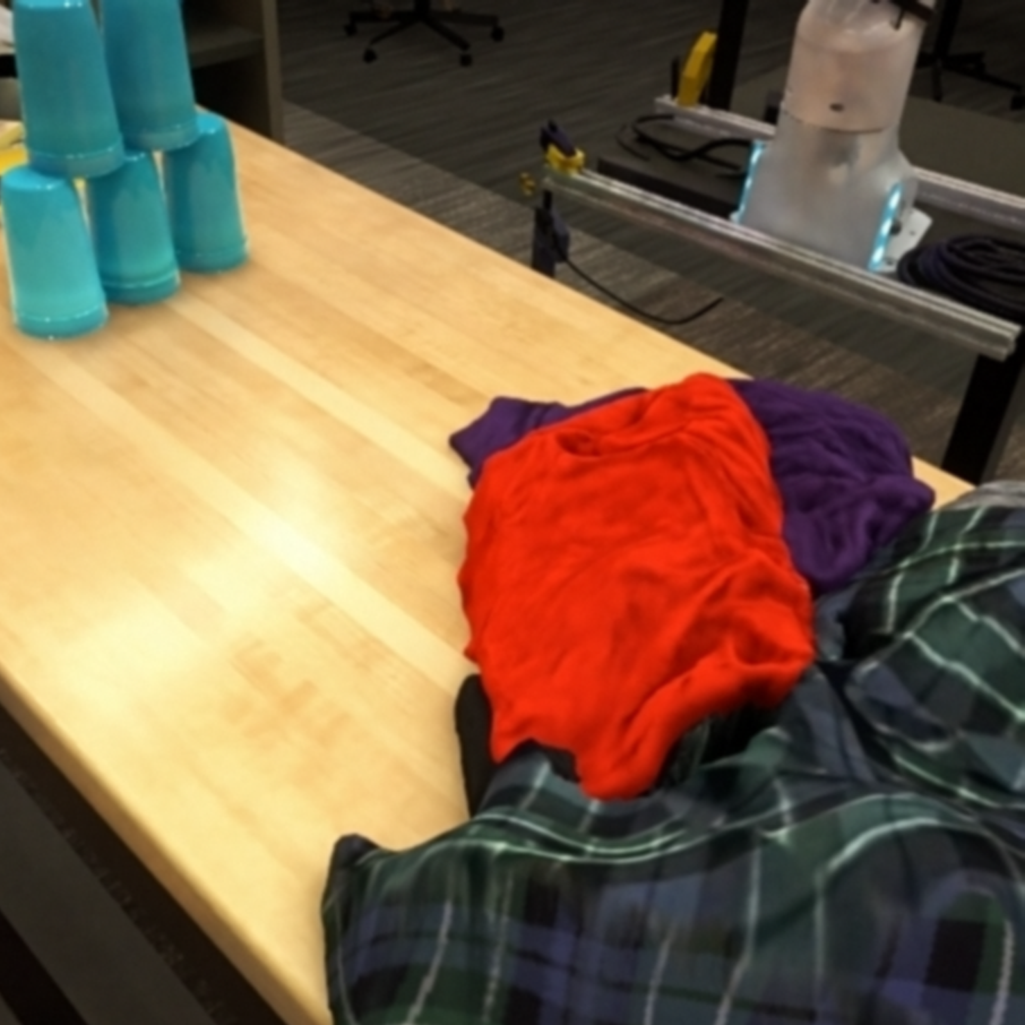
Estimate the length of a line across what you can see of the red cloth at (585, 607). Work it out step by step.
Actual size ~ 17.9 cm
Endpoints: (469, 640), (788, 551)
Apparent size = sqrt((788 - 469)**2 + (640 - 551)**2) = 331 px
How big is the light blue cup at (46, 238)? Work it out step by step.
Actual size ~ 12.5 cm
Endpoints: (35, 172), (65, 338)
Apparent size = sqrt((65 - 35)**2 + (338 - 172)**2) = 169 px
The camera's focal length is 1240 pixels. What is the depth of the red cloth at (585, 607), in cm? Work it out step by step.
Distance from the camera = focal length * actual size / apparent size = 1240 * 17.9 / 331 = 67.1 cm
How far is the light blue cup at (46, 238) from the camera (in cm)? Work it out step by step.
Distance from the camera = focal length * actual size / apparent size = 1240 * 12.5 / 169 = 91.7 cm
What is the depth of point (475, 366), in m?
0.968
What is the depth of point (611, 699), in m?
0.598
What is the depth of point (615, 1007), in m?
0.466
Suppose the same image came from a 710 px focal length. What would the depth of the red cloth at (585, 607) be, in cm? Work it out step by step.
Distance from the camera = focal length * actual size / apparent size = 710 * 17.9 / 331 = 38.4 cm
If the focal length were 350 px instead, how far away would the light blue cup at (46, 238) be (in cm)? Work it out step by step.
Distance from the camera = focal length * actual size / apparent size = 350 * 12.5 / 169 = 25.9 cm
